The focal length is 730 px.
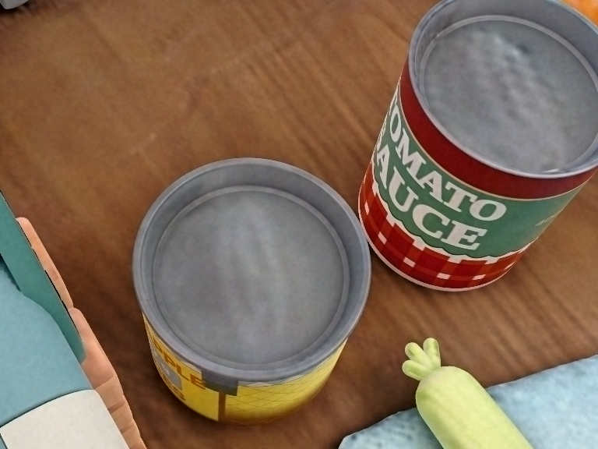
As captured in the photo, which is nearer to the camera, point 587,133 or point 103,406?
point 103,406

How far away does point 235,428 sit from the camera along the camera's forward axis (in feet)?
0.775

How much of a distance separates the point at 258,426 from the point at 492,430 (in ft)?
0.241

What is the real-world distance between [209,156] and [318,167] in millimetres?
42

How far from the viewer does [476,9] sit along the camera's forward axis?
0.736ft

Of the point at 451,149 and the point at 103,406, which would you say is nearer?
the point at 103,406

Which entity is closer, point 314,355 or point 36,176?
point 314,355

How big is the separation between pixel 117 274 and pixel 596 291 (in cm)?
17.5

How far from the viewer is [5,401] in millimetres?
89

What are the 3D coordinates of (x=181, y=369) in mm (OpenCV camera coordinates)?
(-32, 40, 201)

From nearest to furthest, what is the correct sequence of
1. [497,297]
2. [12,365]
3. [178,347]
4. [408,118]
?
[12,365] → [178,347] → [408,118] → [497,297]

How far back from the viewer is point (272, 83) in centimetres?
30.2

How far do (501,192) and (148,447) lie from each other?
0.436ft

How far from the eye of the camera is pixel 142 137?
0.283 metres

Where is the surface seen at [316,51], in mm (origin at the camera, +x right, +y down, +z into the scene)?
(7, -73, 312)

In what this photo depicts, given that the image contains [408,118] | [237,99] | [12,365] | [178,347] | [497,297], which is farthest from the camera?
[237,99]

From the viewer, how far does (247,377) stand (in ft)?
0.612

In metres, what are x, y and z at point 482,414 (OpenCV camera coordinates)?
(0.055, 0.057, 0.219)

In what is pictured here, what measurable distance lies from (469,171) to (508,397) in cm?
8.5

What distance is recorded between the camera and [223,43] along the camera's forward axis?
1.013 ft

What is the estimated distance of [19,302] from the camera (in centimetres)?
9.7

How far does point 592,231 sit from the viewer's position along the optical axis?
285 millimetres

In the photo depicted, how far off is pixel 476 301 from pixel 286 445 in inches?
3.40
